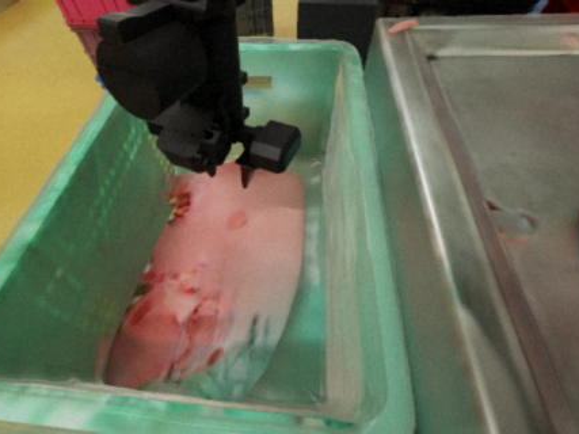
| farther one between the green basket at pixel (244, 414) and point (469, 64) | point (469, 64) |
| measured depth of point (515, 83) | 30 centimeters |
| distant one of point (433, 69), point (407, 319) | point (433, 69) |
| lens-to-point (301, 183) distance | 55 centimeters |
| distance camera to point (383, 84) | 30 centimeters |
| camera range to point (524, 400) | 13 centimeters |
